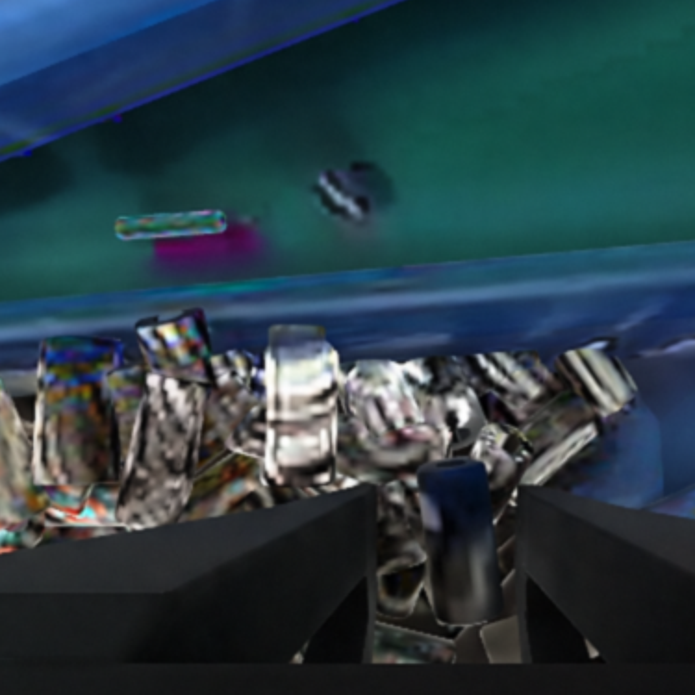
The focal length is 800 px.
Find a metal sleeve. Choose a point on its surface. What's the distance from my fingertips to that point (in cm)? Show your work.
Where the fingertips would meet: at (446, 529), depth: about 11.2 cm
Metal sleeve: at (449, 480), depth: about 10.1 cm
Ahead = object depth - fingertip depth = 10.1 - 11.2 = -1.1 cm
Right of the fingertips: about 0.0 cm
Down from the fingertips: about -0.9 cm
Total distance = sqrt(ahead^2 + right^2 + down^2) = sqrt((-1.1)^2 + 0.0^2 + (-0.9)^2) = 1.4 cm
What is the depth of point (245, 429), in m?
0.110
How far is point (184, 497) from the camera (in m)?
0.109
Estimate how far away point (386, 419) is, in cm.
11.3
